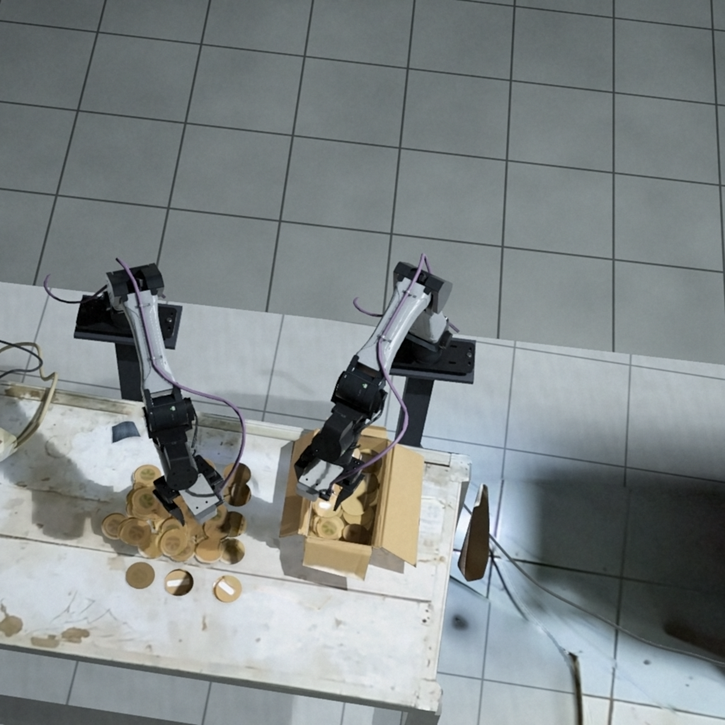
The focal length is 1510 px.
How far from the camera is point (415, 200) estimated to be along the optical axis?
410.8cm

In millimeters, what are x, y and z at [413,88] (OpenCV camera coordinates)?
(145, -786, 4322)

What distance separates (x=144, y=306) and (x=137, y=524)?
0.475 meters

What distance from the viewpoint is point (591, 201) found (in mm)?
4149

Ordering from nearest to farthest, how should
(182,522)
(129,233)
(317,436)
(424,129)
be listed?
(317,436) < (182,522) < (129,233) < (424,129)

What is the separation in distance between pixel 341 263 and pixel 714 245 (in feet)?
3.342

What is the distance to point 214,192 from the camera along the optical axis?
4071 mm

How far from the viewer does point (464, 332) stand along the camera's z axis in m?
3.890

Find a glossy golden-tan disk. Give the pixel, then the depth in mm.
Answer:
(225, 588), 2833 mm

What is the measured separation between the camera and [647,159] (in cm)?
424.3

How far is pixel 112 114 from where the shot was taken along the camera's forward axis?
4.191 m

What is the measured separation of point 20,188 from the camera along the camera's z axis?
4.032 metres

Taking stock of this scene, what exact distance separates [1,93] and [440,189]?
1.251 m

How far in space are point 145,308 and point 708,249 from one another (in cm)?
196.5

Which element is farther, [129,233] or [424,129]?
[424,129]

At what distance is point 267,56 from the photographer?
4345 mm

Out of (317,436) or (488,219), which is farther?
(488,219)

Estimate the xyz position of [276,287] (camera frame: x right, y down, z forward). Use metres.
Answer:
(-0.224, -0.196, 3.923)
